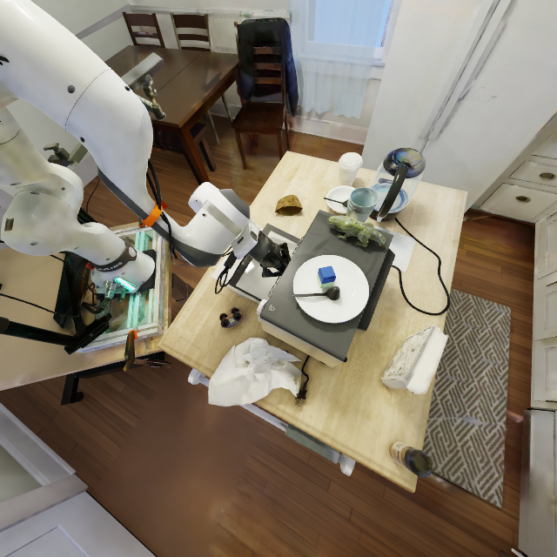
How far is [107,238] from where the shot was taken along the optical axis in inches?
25.91

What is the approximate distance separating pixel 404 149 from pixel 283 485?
5.527ft

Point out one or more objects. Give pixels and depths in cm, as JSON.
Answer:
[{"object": "chair", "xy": [268, 118], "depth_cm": 197.8}, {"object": "kitchen drawer", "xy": [500, 195], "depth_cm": 165.5}, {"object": "crumpled white paper towel", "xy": [247, 370], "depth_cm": 62.5}, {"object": "white plate", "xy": [345, 267], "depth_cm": 54.6}]

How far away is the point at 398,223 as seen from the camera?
0.842 metres

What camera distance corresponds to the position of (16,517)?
98.4 cm

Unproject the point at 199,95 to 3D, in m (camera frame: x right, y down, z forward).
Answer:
(-0.625, -1.455, 1.756)

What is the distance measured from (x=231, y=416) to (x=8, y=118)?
5.049ft

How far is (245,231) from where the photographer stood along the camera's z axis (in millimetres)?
555

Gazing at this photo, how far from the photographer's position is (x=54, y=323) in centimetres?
84.2

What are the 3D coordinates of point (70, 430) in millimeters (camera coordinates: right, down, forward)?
(-1354, 991, 1442)

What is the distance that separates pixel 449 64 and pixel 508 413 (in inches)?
76.01

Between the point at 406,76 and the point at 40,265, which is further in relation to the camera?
the point at 406,76

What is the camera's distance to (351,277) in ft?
1.761

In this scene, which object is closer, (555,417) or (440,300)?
(440,300)

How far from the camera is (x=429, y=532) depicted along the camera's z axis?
3.606 feet

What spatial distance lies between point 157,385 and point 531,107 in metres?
2.697

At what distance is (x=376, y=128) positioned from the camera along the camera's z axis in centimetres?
151.9

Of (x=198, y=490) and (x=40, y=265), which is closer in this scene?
(x=40, y=265)
